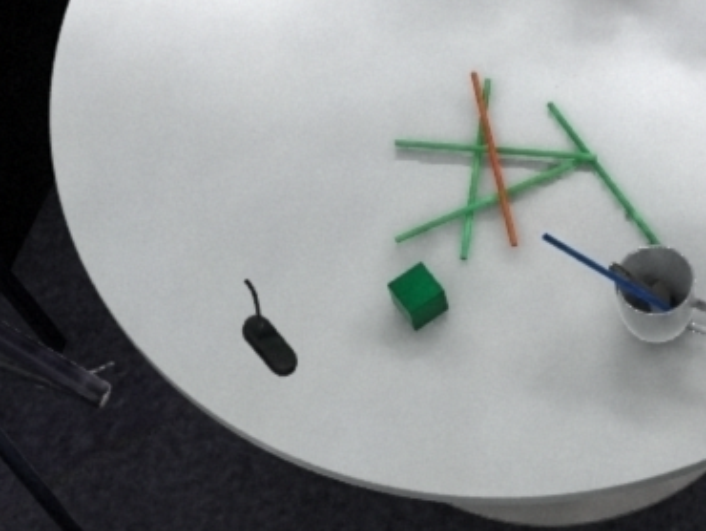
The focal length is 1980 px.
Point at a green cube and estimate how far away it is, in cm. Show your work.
Pixel: (422, 306)
Opposite edges: (402, 273), (434, 318)
Size in the image = √((434 - 402)² + (318 - 273)²) = 55 px
Actual size ≈ 6.6 cm
Distance from the camera = focal length × actual size / size in the image = 1980 × 6.6 / 55 = 237.6 cm
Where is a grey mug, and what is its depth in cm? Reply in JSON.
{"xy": [682, 291], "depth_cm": 227.2}
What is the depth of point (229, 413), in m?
2.288
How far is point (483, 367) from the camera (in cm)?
228.1
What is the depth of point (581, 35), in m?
2.486
